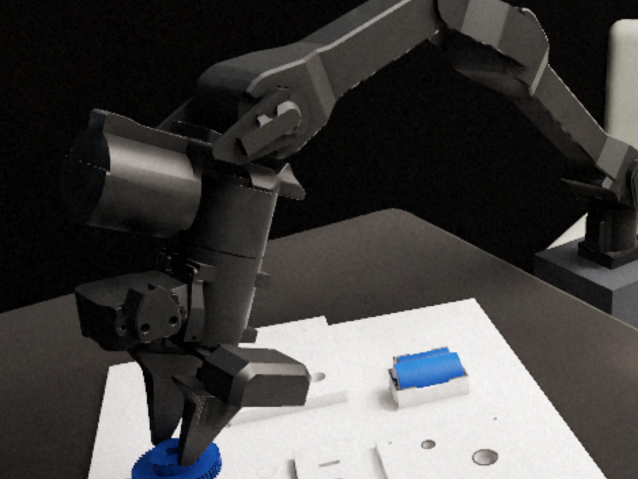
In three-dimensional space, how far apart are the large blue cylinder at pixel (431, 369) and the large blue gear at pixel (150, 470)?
24.1 cm.
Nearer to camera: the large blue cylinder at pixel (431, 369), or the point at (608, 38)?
The large blue cylinder at pixel (431, 369).
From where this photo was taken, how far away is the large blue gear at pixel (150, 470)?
56.6 cm.
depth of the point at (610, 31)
194.2 cm.
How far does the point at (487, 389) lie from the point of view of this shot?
65.9 cm.
